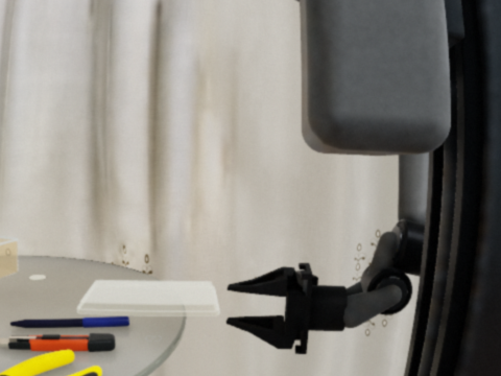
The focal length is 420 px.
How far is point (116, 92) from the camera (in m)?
0.672
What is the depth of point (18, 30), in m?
0.690
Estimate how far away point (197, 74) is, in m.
0.630
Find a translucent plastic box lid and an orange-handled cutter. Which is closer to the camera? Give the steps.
Translucent plastic box lid: at (189, 297), depth ≈ 52.3 cm
Orange-handled cutter: at (95, 344), depth ≈ 38.8 cm
Depths: 38.8 < 52.3
Closer to the camera: orange-handled cutter
